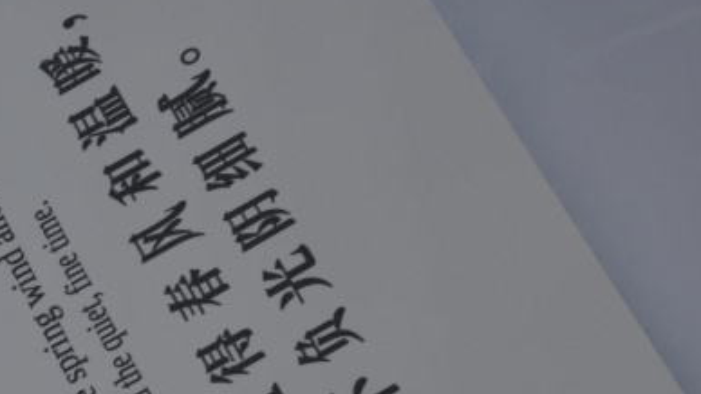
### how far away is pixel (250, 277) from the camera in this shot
0.561 m

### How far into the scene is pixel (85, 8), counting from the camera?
0.597 m

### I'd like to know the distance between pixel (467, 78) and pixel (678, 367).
0.055 m

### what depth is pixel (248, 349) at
0.554 m

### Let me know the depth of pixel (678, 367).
0.536 m

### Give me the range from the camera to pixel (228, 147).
0.575 m

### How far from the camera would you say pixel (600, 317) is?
0.540 m

